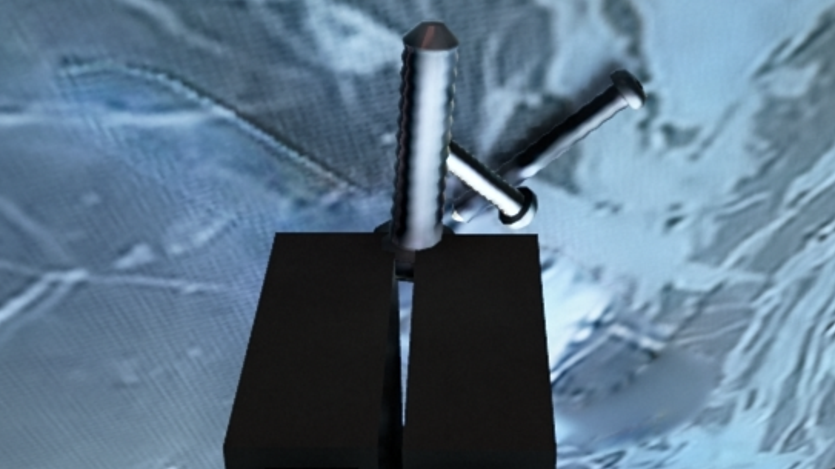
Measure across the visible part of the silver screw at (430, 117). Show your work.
Actual span ≈ 1.5 cm
Edges: (406, 281), (445, 24)
Apparent span = √((445 − 406)² + (281 − 24)²) = 260 px
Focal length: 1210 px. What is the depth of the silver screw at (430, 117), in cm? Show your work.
Depth = focal length × actual span ÷ apparent span = 1210 × 1.5 ÷ 260 = 7.0 cm
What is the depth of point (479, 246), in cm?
6.8
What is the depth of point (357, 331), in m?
0.061
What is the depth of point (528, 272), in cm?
6.6
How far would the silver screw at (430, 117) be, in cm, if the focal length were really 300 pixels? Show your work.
Depth = focal length × actual span ÷ apparent span = 300 × 1.5 ÷ 260 = 1.7 cm
